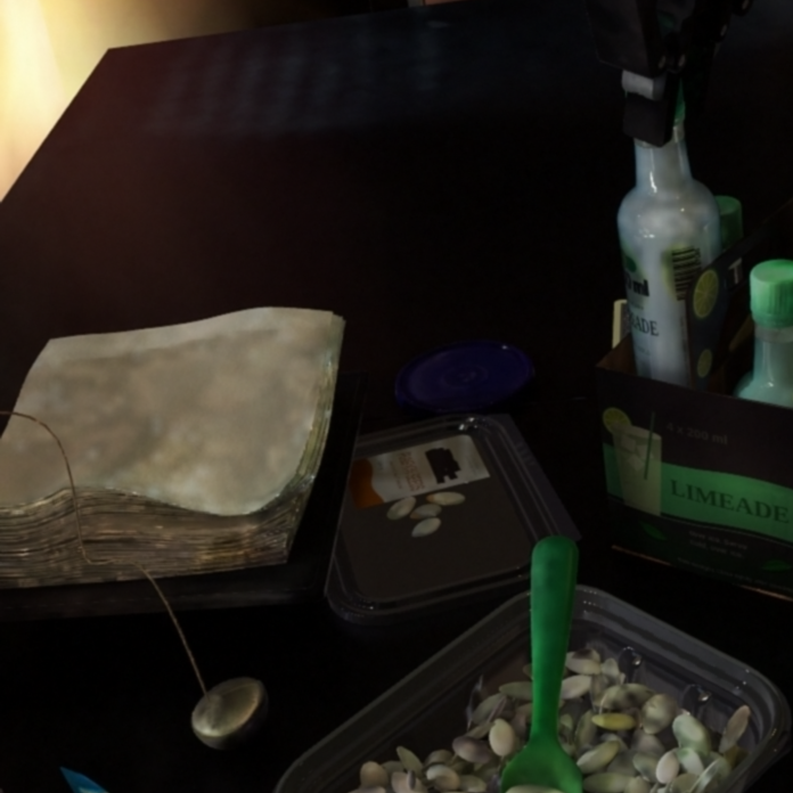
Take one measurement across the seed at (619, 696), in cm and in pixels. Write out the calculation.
Actual span ≈ 2.3 cm
Edge pixels: (593, 700), (648, 693)
Span in pixels = sqrt((648 - 593)^2 + (700 - 693)^2) = 55 px
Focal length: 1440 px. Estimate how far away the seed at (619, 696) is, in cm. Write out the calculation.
Depth = focal length * actual span / span in pixels = 1440 * 2.3 / 55 = 60.2 cm
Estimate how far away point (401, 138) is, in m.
1.335
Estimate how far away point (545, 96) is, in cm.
137.4
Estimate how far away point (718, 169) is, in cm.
117.0
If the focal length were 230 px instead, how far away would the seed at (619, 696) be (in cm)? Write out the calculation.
Depth = focal length * actual span / span in pixels = 230 * 2.3 / 55 = 9.6 cm
